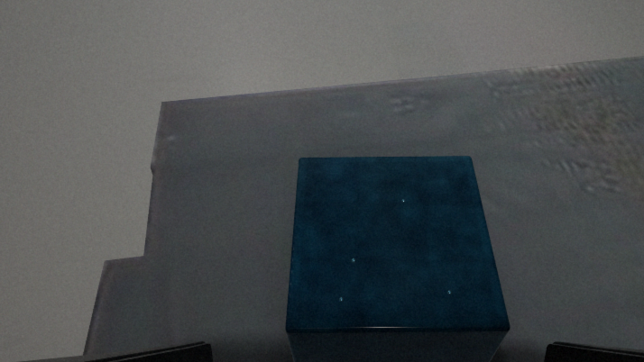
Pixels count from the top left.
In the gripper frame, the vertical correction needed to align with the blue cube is 0.2 cm up.
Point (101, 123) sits 20.7 cm from the gripper's fingertips.
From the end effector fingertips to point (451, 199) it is 5.8 cm.
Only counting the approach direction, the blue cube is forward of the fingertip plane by 2.9 cm.
